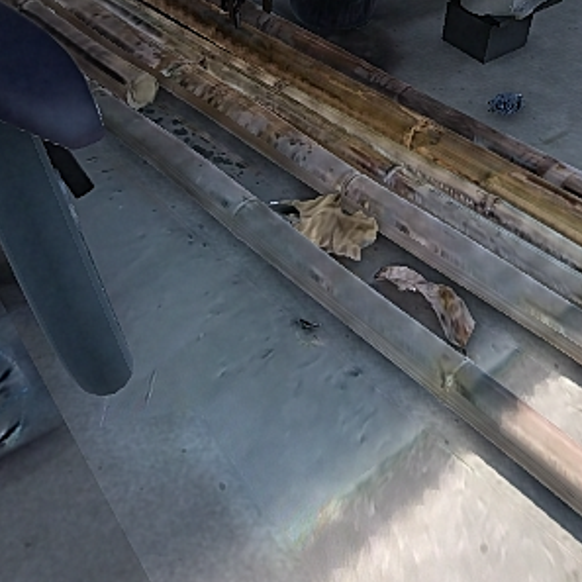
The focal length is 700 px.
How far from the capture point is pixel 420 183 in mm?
1252

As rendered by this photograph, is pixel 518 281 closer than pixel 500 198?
Yes

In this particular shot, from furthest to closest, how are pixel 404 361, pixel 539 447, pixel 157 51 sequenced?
pixel 157 51 > pixel 404 361 > pixel 539 447

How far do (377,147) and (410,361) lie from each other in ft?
1.647

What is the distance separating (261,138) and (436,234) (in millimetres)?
407

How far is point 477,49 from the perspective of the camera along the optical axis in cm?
160.4

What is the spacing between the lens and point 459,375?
3.219ft

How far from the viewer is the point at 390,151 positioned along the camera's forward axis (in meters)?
1.334

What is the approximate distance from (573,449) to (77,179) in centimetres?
72.7

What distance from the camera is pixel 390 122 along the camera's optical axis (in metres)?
1.338

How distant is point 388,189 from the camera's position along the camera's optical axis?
4.182 feet

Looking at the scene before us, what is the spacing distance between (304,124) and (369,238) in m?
0.316

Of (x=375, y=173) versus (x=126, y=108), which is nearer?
(x=375, y=173)

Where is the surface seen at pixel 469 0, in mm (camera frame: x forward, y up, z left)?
(1560, 654, -402)

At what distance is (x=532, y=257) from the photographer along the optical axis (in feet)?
3.723

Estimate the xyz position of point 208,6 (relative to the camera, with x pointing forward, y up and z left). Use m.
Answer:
(1.585, 0.652, 0.188)

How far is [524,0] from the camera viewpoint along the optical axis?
1560 millimetres
